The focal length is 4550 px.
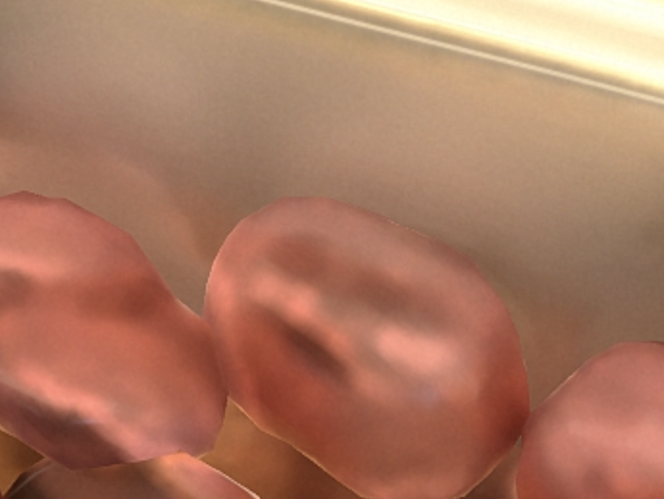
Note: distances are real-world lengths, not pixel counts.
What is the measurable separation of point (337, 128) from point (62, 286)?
48 mm

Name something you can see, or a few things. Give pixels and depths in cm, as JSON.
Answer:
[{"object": "reddish-brown oval food", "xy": [31, 336], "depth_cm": 67.1}]

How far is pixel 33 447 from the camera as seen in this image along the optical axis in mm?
670

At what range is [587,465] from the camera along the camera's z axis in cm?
65.0

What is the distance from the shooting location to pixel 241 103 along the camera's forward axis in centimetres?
69.3

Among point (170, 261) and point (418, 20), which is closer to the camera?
point (418, 20)

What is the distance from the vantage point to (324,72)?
0.68 m

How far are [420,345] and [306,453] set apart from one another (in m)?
0.03

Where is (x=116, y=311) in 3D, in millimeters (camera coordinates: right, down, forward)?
(-32, 9, 675)

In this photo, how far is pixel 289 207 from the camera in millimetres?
684

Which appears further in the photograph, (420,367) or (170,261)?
(170,261)

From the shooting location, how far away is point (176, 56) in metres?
0.69

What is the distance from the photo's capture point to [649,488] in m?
0.65

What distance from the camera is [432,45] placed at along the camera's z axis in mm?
670

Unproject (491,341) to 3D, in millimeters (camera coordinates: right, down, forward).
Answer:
(23, 13, 666)

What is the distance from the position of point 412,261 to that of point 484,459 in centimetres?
3.1
